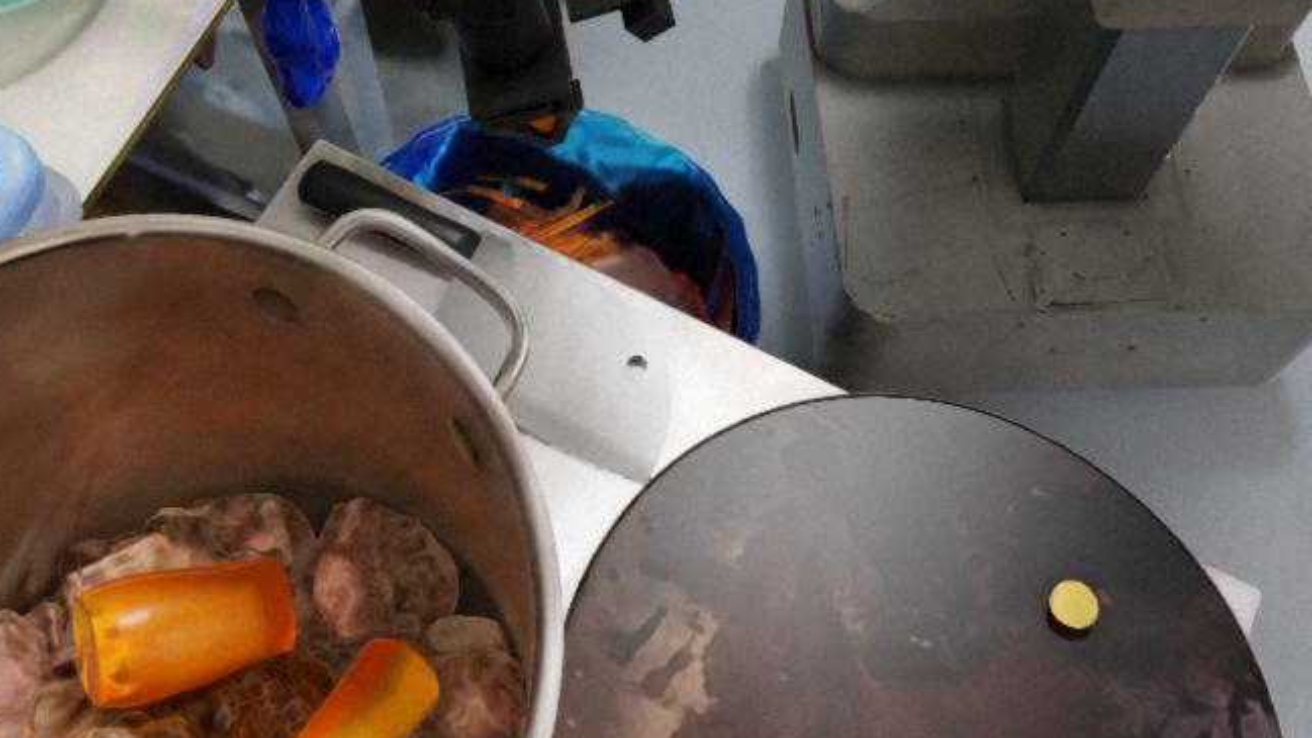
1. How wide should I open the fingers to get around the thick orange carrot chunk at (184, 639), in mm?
55 mm
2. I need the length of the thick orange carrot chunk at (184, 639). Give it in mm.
102 mm
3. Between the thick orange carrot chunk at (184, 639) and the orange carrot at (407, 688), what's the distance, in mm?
106 mm
